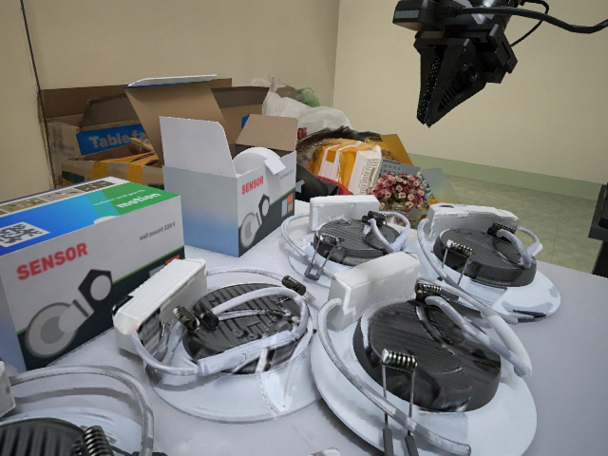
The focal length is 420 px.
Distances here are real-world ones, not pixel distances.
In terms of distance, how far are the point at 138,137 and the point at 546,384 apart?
156.5 centimetres

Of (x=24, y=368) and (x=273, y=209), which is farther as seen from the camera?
(x=273, y=209)

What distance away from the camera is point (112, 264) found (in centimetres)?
25.9

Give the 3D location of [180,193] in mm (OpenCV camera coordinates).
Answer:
(-107, -30, 368)

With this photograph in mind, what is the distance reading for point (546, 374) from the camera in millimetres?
248

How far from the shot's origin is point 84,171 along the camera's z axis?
119.2 cm

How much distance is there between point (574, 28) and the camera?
0.392 meters

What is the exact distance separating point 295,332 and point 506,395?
113 millimetres

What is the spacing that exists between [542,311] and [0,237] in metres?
0.343

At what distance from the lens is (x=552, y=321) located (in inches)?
11.79

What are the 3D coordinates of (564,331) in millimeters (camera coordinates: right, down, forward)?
(179, 71, 290)

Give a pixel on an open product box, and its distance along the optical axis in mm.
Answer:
(185,115), 409 mm

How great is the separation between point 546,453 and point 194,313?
19.5 cm

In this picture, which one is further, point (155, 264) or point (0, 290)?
point (155, 264)

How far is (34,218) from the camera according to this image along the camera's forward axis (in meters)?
0.244

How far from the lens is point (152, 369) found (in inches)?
8.87

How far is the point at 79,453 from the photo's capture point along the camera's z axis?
16.1cm

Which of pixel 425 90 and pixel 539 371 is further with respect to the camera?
pixel 425 90
